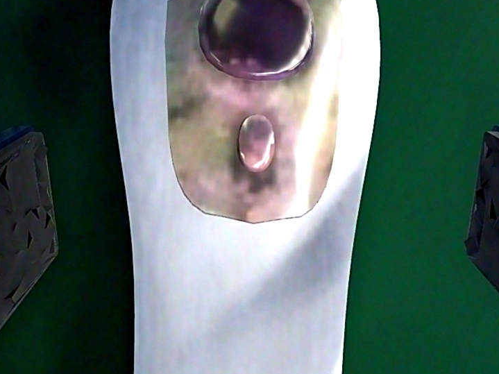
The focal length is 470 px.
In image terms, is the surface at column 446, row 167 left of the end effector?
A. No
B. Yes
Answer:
A.
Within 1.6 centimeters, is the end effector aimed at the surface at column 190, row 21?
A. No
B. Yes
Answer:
A.
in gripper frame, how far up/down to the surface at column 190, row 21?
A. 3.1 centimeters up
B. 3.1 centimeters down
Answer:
A.
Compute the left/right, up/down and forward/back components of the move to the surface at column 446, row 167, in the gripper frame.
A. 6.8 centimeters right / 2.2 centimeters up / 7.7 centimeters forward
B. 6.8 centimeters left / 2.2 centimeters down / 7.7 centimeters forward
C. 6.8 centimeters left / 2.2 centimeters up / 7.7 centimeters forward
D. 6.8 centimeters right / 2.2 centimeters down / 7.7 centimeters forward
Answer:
D.
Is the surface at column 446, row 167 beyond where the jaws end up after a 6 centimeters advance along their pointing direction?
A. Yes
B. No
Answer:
A.
